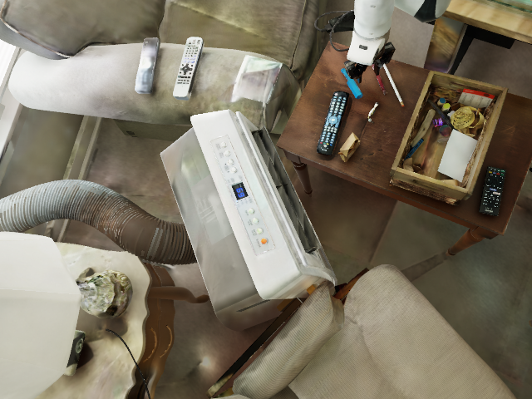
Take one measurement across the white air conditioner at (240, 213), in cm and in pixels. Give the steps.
Physical size ≈ 28.6 cm
Opposite edges: (188, 234), (295, 192)
Size in the image = √((295 - 188)² + (234 - 192)²) = 115 px
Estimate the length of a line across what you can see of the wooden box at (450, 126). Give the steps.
Physical size ≈ 32.0 cm
Opposite edges: (426, 196), (467, 78)
Size in the image = √((467 - 426)² + (196 - 78)²) = 125 px
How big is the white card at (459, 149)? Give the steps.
Physical size ≈ 12.5 cm
Opposite edges: (449, 176), (465, 134)
Size in the image = √((465 - 449)² + (176 - 134)²) = 45 px
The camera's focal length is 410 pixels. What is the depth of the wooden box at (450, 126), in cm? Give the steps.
Depth = focal length × physical size / size in the image = 410 × 32.0 / 125 = 105.0 cm
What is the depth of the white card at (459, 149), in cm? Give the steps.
Depth = focal length × physical size / size in the image = 410 × 12.5 / 45 = 113.9 cm
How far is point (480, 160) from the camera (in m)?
0.988
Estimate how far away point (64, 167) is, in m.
1.966
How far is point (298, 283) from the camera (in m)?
0.940
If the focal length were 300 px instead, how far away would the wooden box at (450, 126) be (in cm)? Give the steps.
Depth = focal length × physical size / size in the image = 300 × 32.0 / 125 = 76.8 cm
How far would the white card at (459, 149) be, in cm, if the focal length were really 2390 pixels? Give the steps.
Depth = focal length × physical size / size in the image = 2390 × 12.5 / 45 = 663.9 cm
